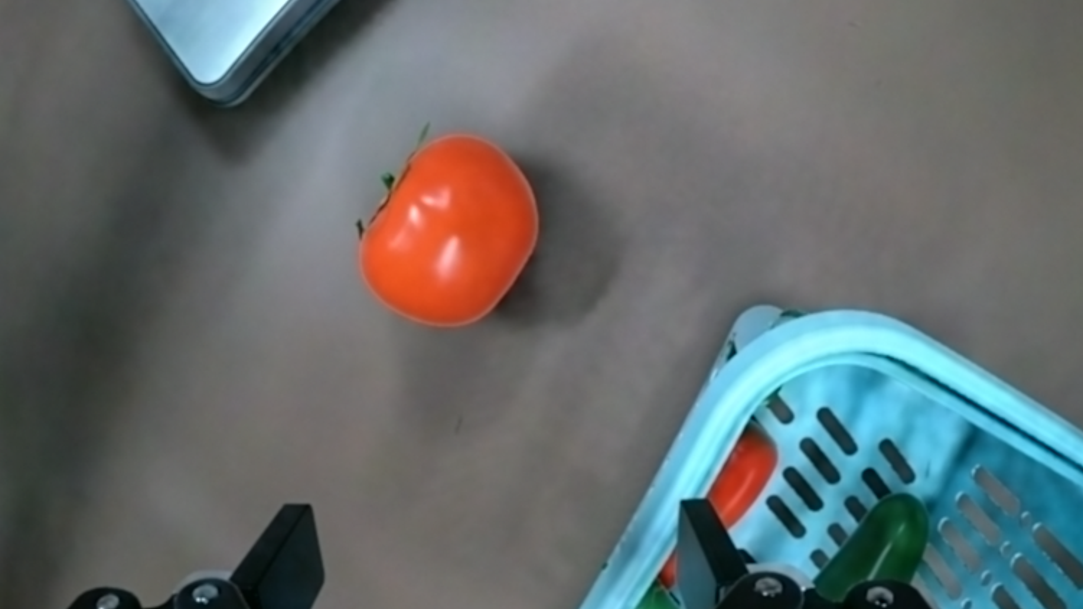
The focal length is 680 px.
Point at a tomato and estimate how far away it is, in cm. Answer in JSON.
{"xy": [426, 234], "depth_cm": 24.7}
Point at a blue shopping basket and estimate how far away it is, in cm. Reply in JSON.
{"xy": [904, 388], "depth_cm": 30.8}
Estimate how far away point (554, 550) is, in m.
0.373
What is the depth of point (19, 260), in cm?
40.6
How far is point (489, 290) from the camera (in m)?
0.268
